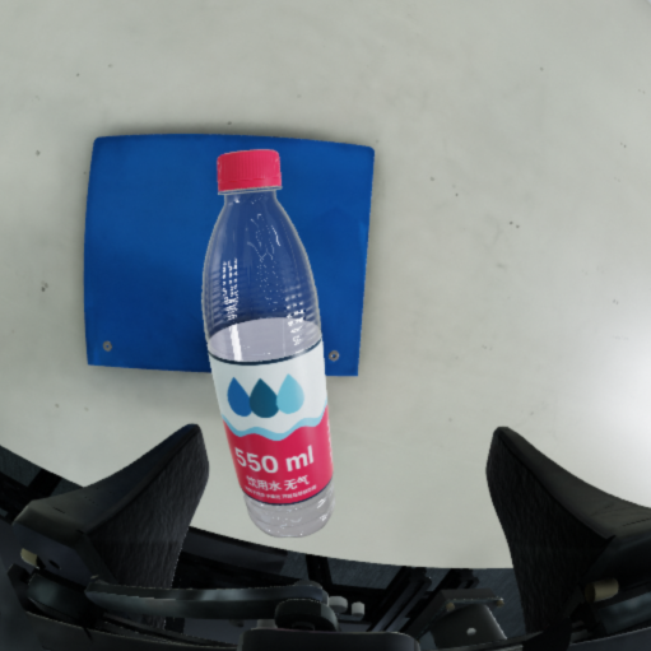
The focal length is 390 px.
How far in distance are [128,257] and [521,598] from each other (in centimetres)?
26.0

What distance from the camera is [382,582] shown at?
135.0 centimetres

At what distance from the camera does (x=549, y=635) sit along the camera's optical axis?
0.01 metres

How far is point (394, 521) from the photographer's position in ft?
1.07

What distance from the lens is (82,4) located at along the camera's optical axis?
18.5 cm

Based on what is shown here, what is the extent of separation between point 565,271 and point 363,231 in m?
0.18

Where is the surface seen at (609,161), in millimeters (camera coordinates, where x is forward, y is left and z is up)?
(265, -256, 149)

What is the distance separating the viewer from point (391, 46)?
22.5 cm

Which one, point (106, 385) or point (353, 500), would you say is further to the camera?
point (353, 500)

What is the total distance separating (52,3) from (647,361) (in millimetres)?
665

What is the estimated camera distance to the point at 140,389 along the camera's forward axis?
10.45 inches

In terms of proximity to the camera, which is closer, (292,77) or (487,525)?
(292,77)

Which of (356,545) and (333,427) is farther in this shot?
(356,545)

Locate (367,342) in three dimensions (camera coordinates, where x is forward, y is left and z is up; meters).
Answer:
(0.278, -0.030, -0.012)

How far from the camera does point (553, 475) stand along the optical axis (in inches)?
3.36

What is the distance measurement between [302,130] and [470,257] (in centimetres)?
15.1

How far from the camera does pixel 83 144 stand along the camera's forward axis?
21.7 centimetres

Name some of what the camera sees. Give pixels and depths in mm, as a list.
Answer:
- water bottle (287, 386): 188 mm
